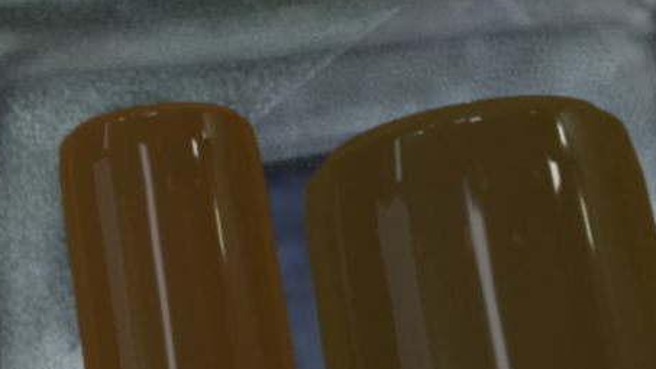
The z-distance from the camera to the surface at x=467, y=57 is 0.289 m.
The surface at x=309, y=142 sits 0.290 m from the camera.
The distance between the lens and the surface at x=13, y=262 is 0.278 m.
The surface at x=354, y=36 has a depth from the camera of 0.284 m.
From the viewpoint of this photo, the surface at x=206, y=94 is 0.291 m away.
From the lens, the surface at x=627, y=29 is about 0.290 m away.
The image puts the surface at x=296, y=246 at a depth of 0.288 m.
